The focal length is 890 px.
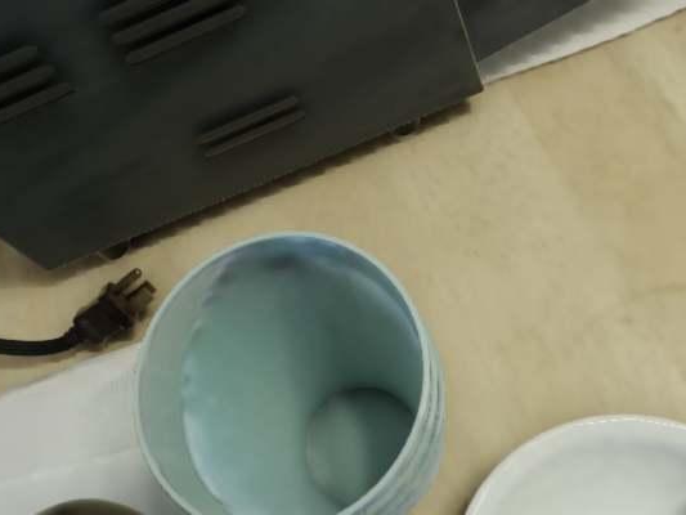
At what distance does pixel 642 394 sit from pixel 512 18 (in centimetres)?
18.6

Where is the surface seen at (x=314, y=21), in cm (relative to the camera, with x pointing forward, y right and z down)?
(34.8, -1.1, -9.3)

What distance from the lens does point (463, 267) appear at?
16.74 inches

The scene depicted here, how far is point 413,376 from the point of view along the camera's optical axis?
0.326 metres

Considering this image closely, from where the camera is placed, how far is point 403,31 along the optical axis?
37.2cm

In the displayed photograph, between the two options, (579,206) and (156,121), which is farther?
(579,206)

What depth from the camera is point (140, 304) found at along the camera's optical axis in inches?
16.98

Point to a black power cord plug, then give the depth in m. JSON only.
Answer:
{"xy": [104, 321], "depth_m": 0.429}

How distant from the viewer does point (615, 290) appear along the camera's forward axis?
40.6 centimetres

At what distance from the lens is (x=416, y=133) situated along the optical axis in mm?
457

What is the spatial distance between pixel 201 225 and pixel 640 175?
0.721ft

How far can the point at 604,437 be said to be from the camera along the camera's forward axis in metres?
0.350

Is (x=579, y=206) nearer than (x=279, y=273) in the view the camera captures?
No

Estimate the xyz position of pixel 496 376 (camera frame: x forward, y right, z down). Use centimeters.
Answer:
(40.3, 6.9, 5.4)

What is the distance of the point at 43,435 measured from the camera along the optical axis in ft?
1.423

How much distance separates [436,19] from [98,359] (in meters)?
0.232

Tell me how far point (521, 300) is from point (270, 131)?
139 mm

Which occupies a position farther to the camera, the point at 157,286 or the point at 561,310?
the point at 157,286
